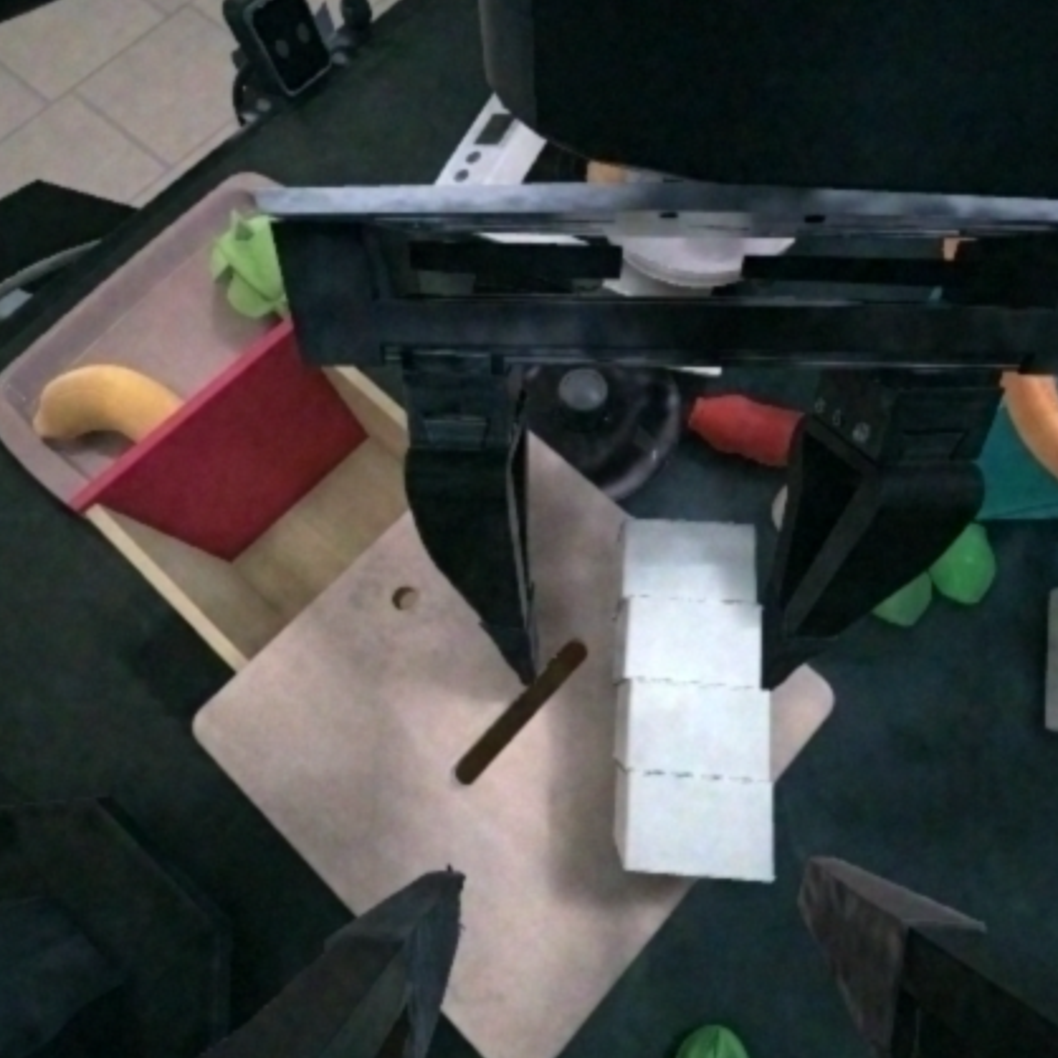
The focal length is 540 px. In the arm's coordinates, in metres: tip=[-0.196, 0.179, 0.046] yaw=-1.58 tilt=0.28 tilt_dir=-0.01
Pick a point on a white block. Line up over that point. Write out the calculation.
White block: pixel (644, 550)
Going straight down, the gripper lands at: (607, 828)
Offset right in the picture ≈ 0.008 m
Offset up in the picture ≈ 0.077 m
Picture right, in the arm's axes = (cos(yaw), sin(yaw)) = (cos(-1.58), sin(-1.58)) = (-0.009, -1.000)
Picture up, in the arm's axes = (-sin(yaw), cos(yaw)) = (1.000, -0.009)
Move = offset right × picture right + offset up × picture up = 0.008 × (-0.009, -1.000) + 0.077 × (1.000, -0.009) = (0.077, -0.009) m
Goal = tip + move = (-0.196, 0.179) + (0.077, -0.009) = (-0.119, 0.170) m
Distance to move = √(0.077² + (-0.009)²) = 0.078 m
Lined up before the move (within 0.02 m)? 0.078 ≥ 0.02, so no
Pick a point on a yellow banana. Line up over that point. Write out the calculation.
Yellow banana: pixel (82, 398)
Going straight down, the gripper lands at: (607, 828)
Offset right in the picture ≈ -0.263 m
Offset up in the picture ≈ 0.194 m
Picture right, in the arm's axes = (cos(yaw), sin(yaw)) = (cos(-1.58), sin(-1.58)) = (-0.009, -1.000)
Picture up, in the arm's axes = (-sin(yaw), cos(yaw)) = (1.000, -0.009)
Move = offset right × picture right + offset up × picture up = -0.263 × (-0.009, -1.000) + 0.194 × (1.000, -0.009) = (0.196, 0.261) m
Goal = tip + move = (-0.196, 0.179) + (0.196, 0.261) = (0.000, 0.440) m
Distance to move = √(0.196² + 0.261²) = 0.326 m
Lined up before the move (within 0.02 m)? 0.326 ≥ 0.02, so no
